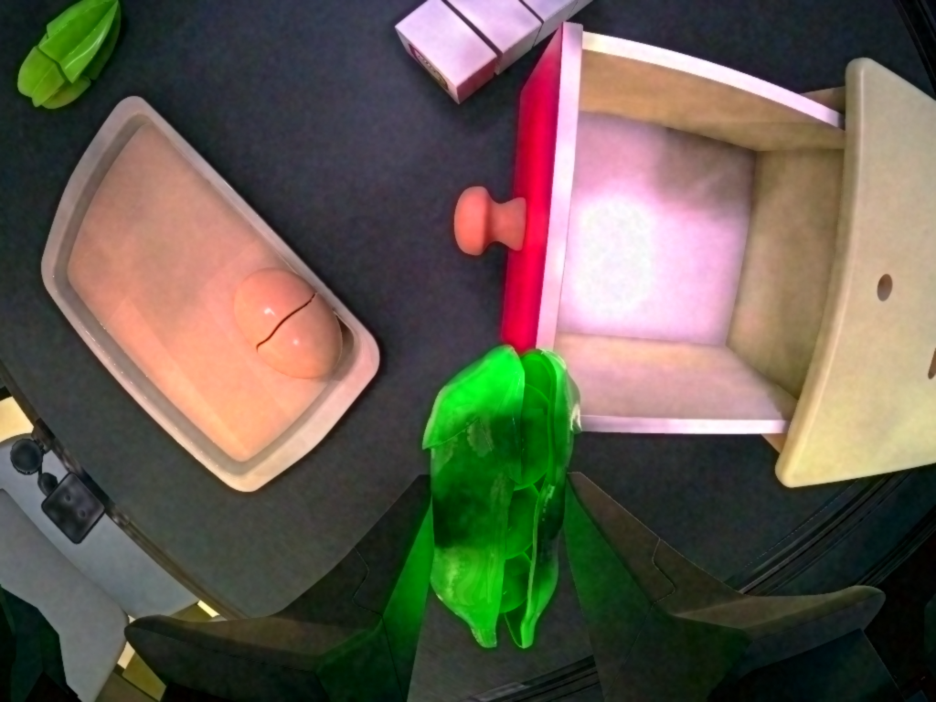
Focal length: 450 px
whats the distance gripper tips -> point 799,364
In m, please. about 0.14 m
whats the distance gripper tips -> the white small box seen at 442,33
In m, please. about 0.16 m
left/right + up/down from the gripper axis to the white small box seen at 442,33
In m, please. 0.02 m left and 0.14 m up
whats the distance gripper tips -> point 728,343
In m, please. about 0.17 m
